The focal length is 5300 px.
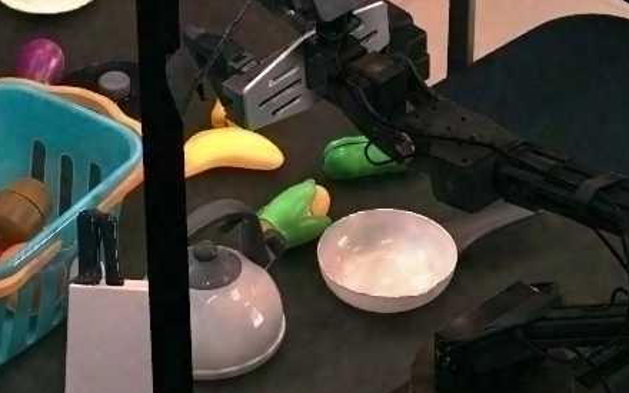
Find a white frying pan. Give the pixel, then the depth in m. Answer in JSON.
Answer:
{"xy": [378, 266], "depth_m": 4.298}

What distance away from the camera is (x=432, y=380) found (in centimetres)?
402.6

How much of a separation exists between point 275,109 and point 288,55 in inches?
1.79

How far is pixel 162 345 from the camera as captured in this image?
11.606 ft

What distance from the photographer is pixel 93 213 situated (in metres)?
4.08

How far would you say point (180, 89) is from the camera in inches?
133.93

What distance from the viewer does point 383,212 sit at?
4.31 m

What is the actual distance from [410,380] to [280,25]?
627 millimetres

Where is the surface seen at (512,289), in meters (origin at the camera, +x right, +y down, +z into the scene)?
(0.150, 0.070, 4.018)

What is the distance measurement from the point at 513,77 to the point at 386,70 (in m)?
1.04

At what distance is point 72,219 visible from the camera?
4145 millimetres

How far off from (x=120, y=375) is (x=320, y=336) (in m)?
0.23

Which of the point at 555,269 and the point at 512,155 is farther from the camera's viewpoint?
the point at 555,269

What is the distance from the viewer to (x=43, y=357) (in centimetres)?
421.6

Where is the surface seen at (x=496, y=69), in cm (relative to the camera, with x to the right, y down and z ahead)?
(17.2, -12.0, 499.9)

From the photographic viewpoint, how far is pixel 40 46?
4.49m

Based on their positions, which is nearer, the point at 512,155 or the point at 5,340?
the point at 512,155
